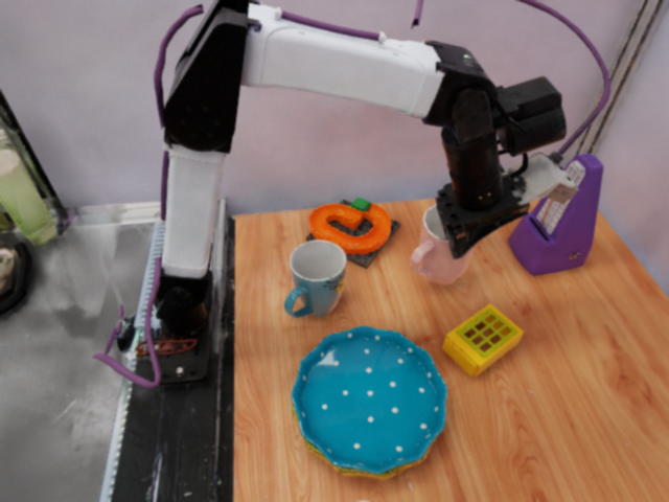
What distance is the blue plate at [392, 420] from the camera at? Report lengths in metres. Reply in plain English. -> It's roughly 0.591 m from the lens.
depth from camera for the spot at pixel [444, 59]
Report lengths in metres. Reply in plain English. -> I'd estimate 0.439 m.
Depth check: is the yellow block at [475, 365] in front of the spot at pixel [160, 132] from the camera's point of view? Answer yes or no. -> yes
What's nearer the camera in this picture, the spot at pixel [568, 132] or the blue mug at [326, 282]? Reply in plain English. -> The blue mug at [326, 282] is the nearer one.
Taking depth into account, what's the distance between the blue mug at [326, 282] and the blue plate at [392, 420]? Report lengths in metres. Reply in plain English. -> Close to 0.201 m.
